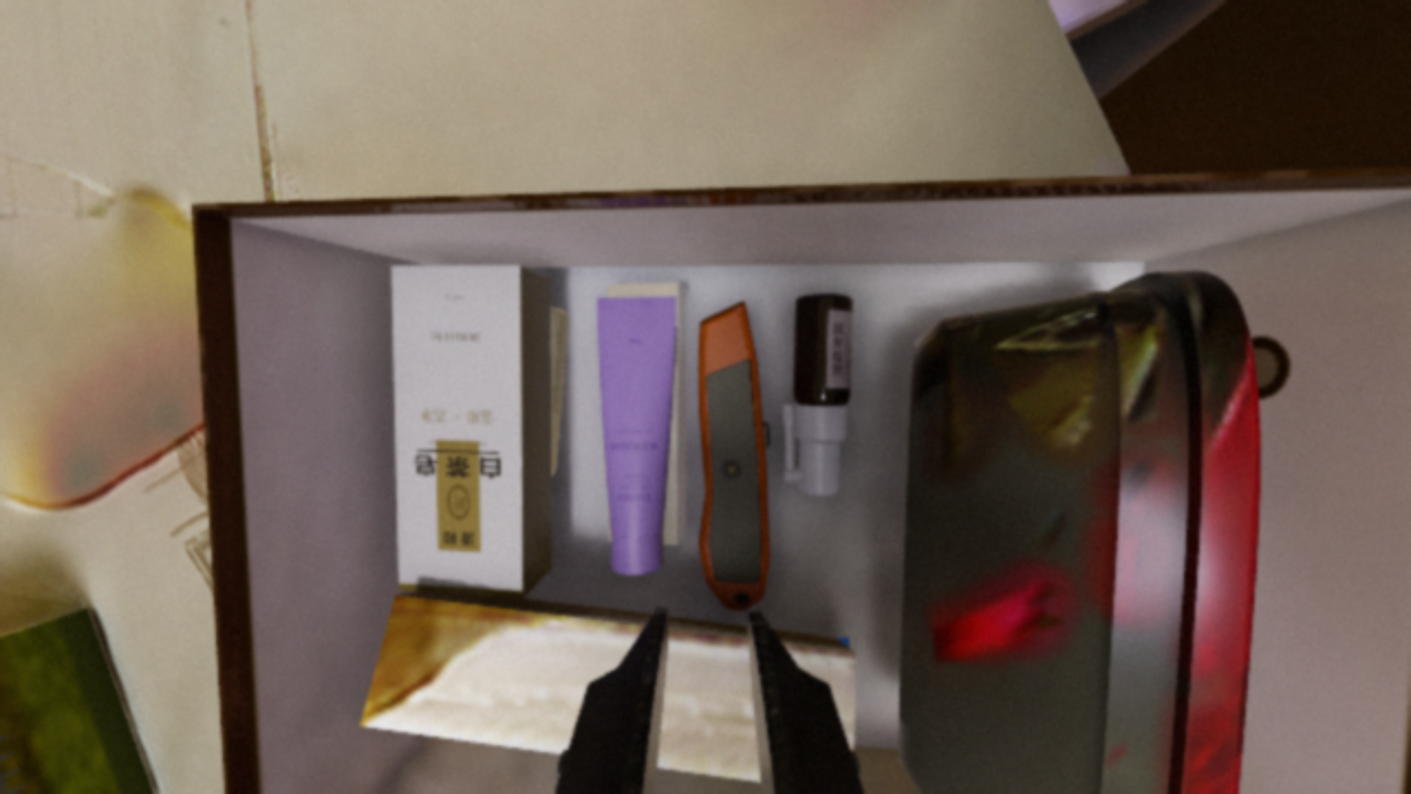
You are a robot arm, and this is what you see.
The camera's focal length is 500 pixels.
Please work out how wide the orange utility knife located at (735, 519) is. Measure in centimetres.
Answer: about 2.9 cm
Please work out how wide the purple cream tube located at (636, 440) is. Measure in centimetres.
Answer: about 2.8 cm
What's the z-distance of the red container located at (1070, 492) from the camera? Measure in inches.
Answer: about 5.6 in
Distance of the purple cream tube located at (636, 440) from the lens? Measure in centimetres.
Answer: about 21.2 cm
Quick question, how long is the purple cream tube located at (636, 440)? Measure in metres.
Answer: about 0.120 m
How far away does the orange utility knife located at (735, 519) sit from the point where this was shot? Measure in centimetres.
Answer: about 23.3 cm
